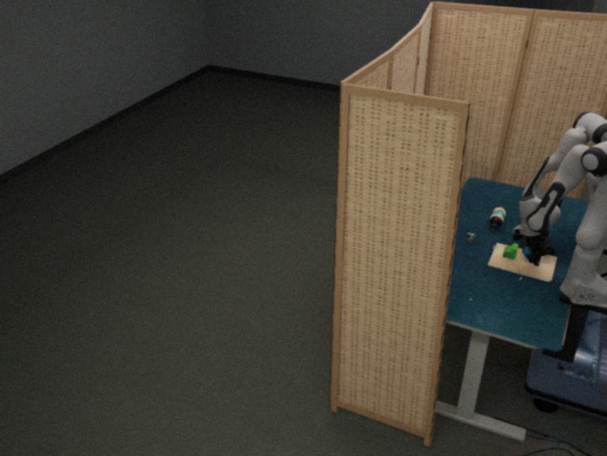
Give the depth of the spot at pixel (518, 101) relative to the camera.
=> 3.68 meters
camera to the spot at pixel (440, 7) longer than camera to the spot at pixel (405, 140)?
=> Yes
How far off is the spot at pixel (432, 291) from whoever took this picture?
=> 2.67 meters
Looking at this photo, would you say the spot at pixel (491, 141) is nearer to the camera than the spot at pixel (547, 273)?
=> No
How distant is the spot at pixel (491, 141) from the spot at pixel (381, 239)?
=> 1.56 meters
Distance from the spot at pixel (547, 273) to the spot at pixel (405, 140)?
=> 1.13 meters
